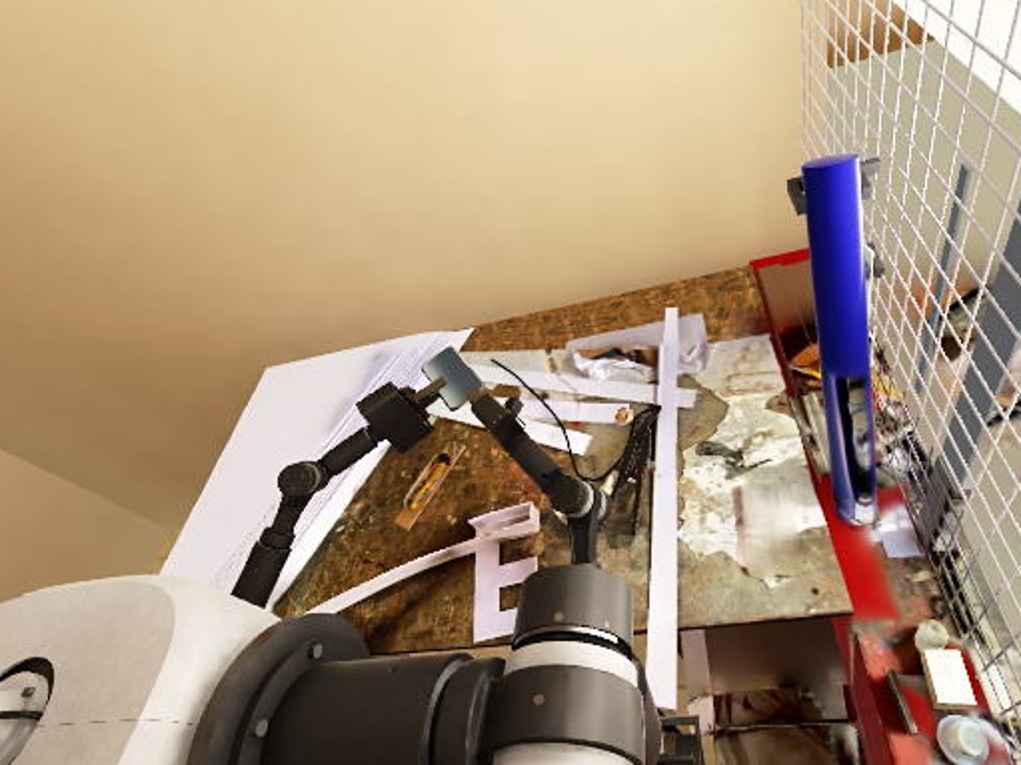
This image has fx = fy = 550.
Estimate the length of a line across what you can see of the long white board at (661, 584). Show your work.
Real span ≈ 64.9 cm
Opposite edges: (661, 363), (661, 709)
Apparent span = 709 - 363 = 346 px
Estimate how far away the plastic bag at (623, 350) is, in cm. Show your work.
Real span ≈ 25.0 cm
Opposite edges: (565, 350), (663, 350)
Apparent span = 663 - 565 = 98 px
Depth = focal length · real span / apparent span = 550 · 25.0 / 98 = 140.3 cm
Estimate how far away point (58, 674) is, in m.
0.41
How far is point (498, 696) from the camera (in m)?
0.37
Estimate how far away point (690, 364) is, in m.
1.23
